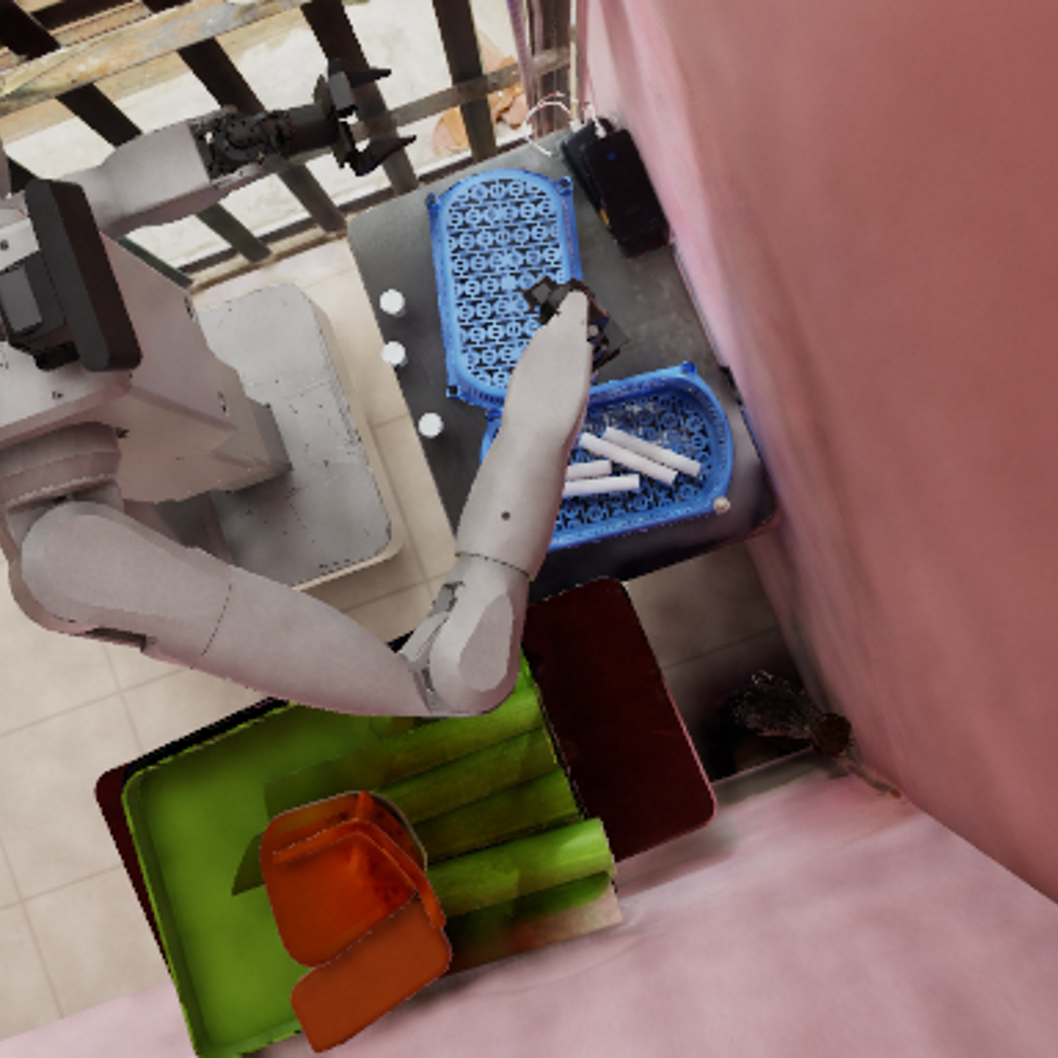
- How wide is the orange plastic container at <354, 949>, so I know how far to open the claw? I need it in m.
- Approximately 0.20 m.
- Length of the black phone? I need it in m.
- Somewhere around 0.18 m.
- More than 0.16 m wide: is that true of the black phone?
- No.
